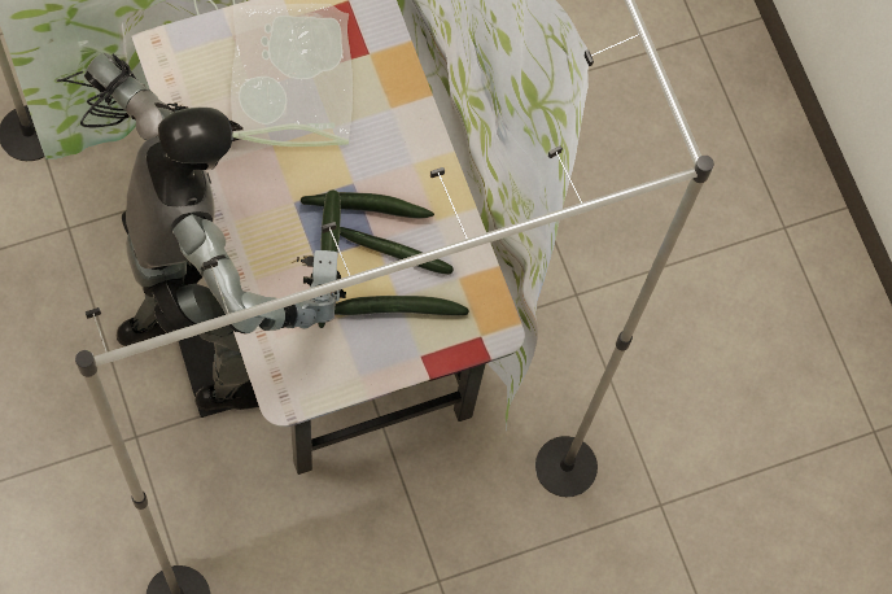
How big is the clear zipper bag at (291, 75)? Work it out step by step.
Real size ~ 27.1 cm
Endpoints: (232, 75), (352, 75)
Size in the image = 352 - 232 = 120 px
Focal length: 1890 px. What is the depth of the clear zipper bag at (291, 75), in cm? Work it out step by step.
Distance = focal length * real size / size in the image = 1890 * 27.1 / 120 = 426.8 cm
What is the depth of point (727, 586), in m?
4.76
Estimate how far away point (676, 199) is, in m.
5.07
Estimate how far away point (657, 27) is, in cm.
522.9
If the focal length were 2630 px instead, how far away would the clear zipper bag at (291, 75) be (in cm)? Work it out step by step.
Distance = focal length * real size / size in the image = 2630 * 27.1 / 120 = 593.9 cm
